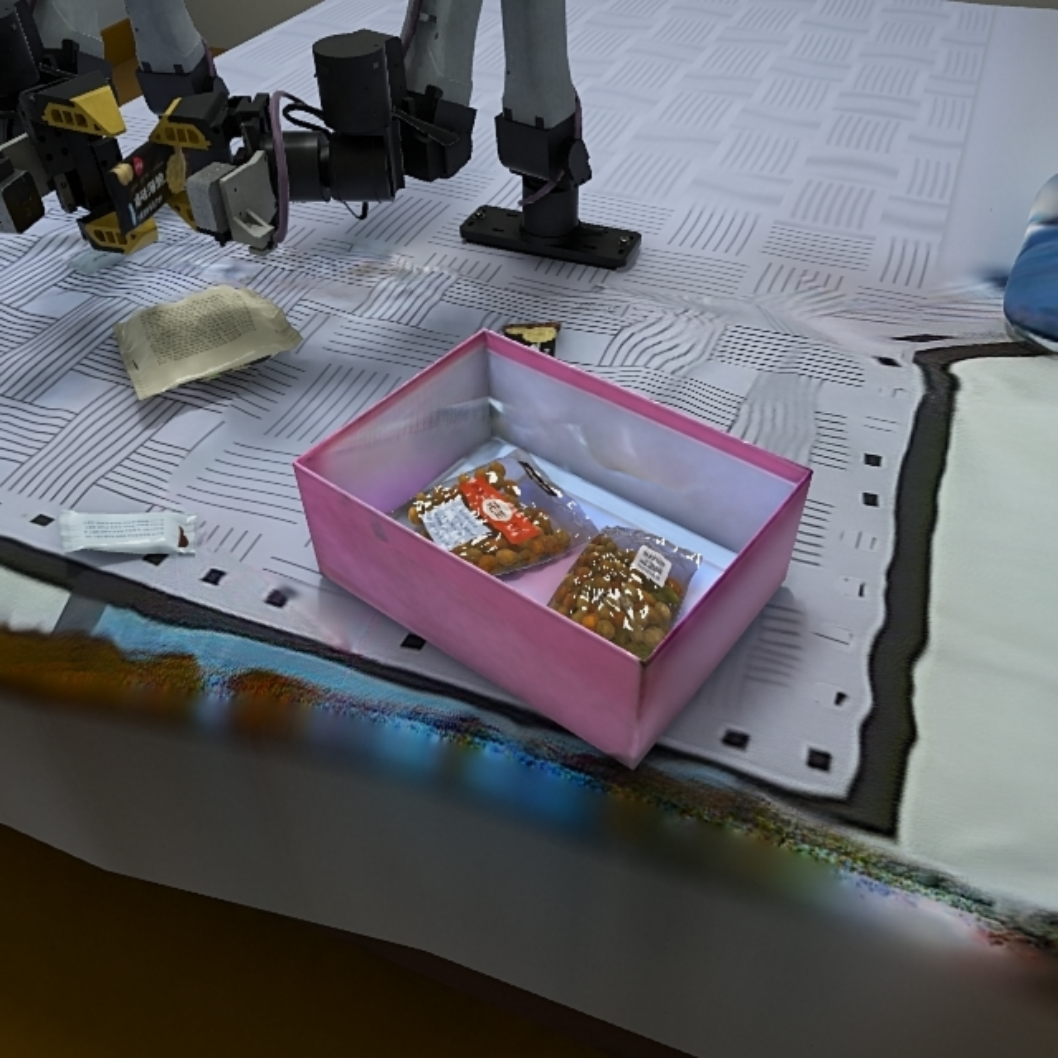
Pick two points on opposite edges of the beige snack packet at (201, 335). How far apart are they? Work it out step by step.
Actual size ≈ 15.5 cm
Opposite edges: (122, 360), (282, 310)
Size in pixels = √((282 - 122)² + (360 - 310)²) = 168 px
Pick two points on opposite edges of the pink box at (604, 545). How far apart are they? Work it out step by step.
Actual size ≈ 30.6 cm
Opposite edges: (377, 402), (742, 632)
Size in pixels = √((742 - 377)² + (632 - 402)²) = 431 px
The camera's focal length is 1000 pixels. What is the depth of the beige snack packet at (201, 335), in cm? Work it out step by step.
Depth = focal length · actual size / size in pixels = 1000 · 15.5 / 168 = 92.3 cm
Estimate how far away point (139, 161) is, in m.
0.811
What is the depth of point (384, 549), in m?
0.656
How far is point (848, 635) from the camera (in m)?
0.703
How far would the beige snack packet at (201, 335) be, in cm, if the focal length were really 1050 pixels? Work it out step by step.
Depth = focal length · actual size / size in pixels = 1050 · 15.5 / 168 = 96.9 cm
